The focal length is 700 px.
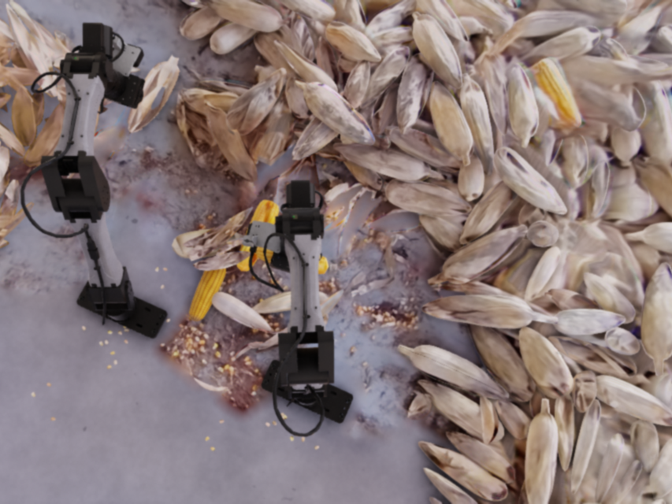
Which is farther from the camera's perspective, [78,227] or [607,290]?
[607,290]

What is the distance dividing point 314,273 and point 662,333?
2.730ft

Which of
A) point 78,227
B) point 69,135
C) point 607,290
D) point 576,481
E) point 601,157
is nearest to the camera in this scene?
point 69,135

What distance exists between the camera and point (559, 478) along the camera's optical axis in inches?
59.23

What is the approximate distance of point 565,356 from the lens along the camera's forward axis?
160.2 centimetres

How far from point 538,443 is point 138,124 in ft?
3.901

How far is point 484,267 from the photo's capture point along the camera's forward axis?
1596 millimetres

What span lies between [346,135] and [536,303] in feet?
1.907

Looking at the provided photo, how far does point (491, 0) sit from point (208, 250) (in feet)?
3.035

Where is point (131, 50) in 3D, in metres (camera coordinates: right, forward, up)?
(-0.438, 1.507, 0.432)

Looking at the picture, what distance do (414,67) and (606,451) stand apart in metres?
0.963

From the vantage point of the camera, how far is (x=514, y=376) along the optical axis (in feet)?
5.115

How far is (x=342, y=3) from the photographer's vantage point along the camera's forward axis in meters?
1.806

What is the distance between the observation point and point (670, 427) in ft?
5.141

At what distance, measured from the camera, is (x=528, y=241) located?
1.631 meters

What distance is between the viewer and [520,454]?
1544 mm

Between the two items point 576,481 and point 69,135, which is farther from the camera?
point 576,481

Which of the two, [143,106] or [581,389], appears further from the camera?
[143,106]

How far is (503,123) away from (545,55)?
0.220 meters

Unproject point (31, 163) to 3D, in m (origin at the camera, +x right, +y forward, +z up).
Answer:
(-0.707, 1.627, 0.206)

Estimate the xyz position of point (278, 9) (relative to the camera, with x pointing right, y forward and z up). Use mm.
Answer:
(-148, 1806, 626)

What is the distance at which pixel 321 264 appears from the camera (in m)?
1.469

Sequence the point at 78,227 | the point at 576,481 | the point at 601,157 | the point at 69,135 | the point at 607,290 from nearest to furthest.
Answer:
the point at 69,135
the point at 78,227
the point at 576,481
the point at 607,290
the point at 601,157
